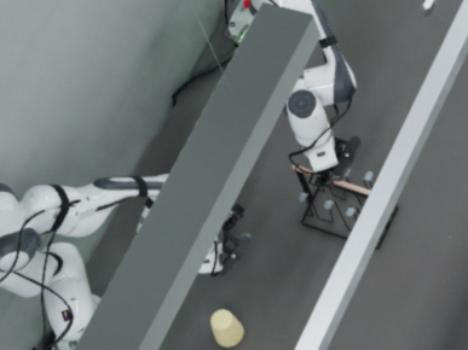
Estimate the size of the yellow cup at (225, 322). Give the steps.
Actual span ≈ 10.0 cm
Endpoints: (221, 309), (233, 345)
Span in pixels = √((233 - 221)² + (345 - 309)²) = 38 px
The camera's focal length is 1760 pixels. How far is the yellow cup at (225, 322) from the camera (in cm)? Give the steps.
Depth = focal length · actual span / span in pixels = 1760 · 10.0 / 38 = 463.2 cm
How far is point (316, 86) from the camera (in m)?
4.200
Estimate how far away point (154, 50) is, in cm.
473.2
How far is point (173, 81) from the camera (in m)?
4.874
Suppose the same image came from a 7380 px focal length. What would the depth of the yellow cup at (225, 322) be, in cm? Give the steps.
Depth = focal length · actual span / span in pixels = 7380 · 10.0 / 38 = 1942.1 cm
